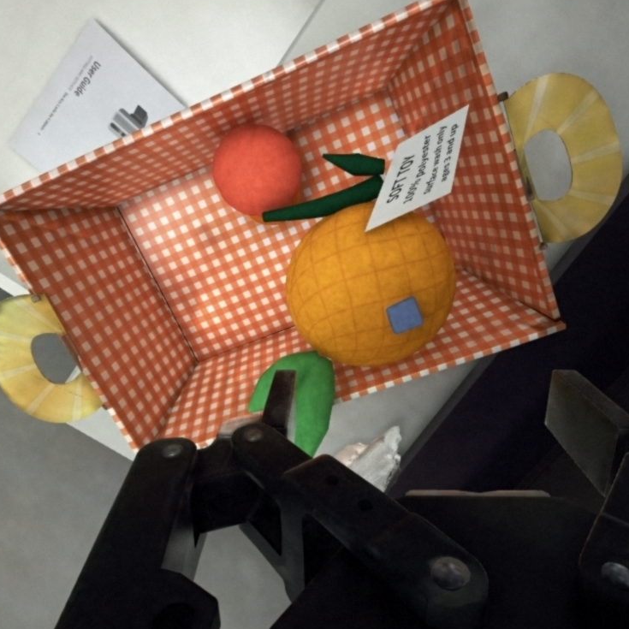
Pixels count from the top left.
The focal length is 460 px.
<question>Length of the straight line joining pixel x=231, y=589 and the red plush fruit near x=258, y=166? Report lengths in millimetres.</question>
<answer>417 mm.</answer>
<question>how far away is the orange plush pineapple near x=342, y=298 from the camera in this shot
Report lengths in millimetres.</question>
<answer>231 mm.</answer>
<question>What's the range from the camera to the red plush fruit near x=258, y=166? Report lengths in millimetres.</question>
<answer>250 mm.</answer>
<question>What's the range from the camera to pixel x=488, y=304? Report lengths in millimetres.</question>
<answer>294 mm.</answer>
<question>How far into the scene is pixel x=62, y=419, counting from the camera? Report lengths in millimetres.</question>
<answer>275 mm.</answer>
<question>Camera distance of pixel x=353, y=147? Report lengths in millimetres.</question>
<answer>315 mm.</answer>
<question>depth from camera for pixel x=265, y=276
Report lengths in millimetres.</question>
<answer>348 mm.</answer>
